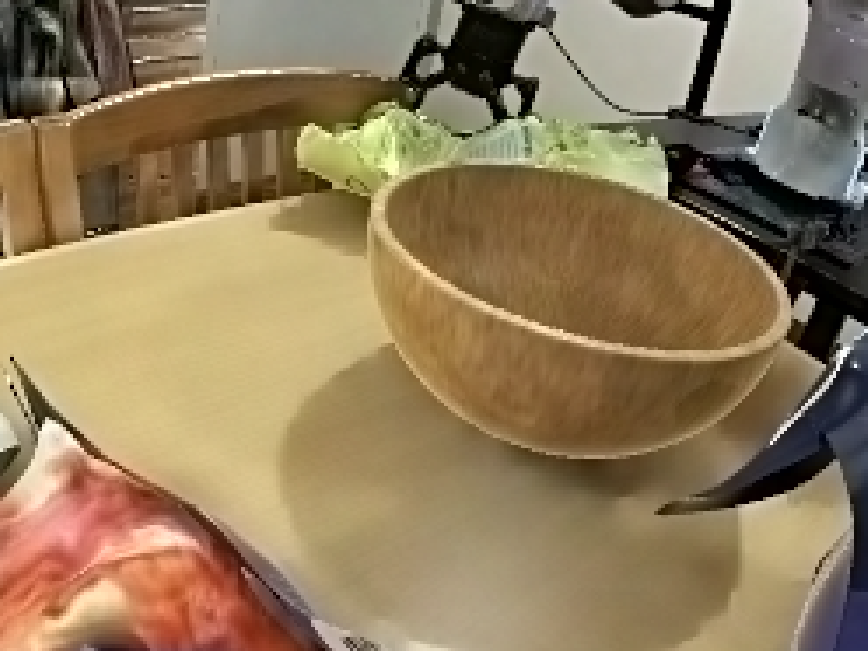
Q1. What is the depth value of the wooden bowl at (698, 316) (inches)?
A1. Roughly 22.6 inches.

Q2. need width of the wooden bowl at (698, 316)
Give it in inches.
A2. 9.2 inches or so.

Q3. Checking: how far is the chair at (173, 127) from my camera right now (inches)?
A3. Its depth is about 28.8 inches.

